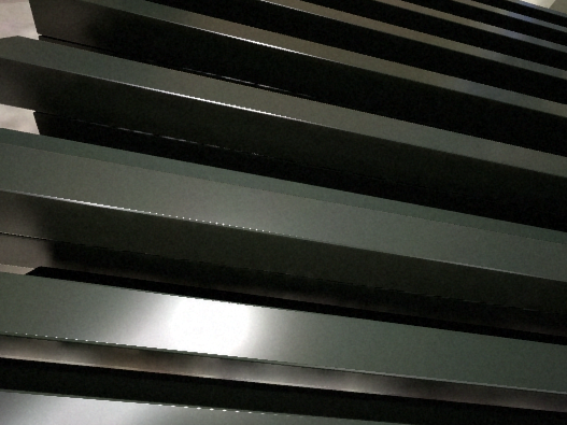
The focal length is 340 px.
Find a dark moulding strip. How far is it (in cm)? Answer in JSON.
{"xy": [471, 261], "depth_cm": 5.0}
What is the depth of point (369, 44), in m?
0.104
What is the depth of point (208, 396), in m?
0.046
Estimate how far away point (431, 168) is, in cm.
7.1
